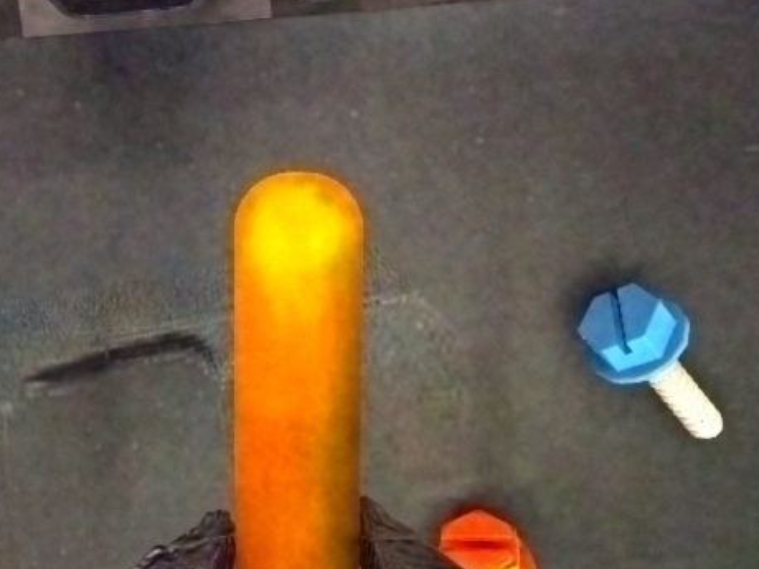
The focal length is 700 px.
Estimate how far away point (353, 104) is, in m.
0.239
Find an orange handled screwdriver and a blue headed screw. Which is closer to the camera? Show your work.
Orange handled screwdriver: at (311, 493), depth ≈ 9.9 cm
Blue headed screw: at (624, 347), depth ≈ 22.0 cm
Depths: 9.9 < 22.0
Closer to the camera: orange handled screwdriver
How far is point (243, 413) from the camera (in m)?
0.102
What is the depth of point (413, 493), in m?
0.249
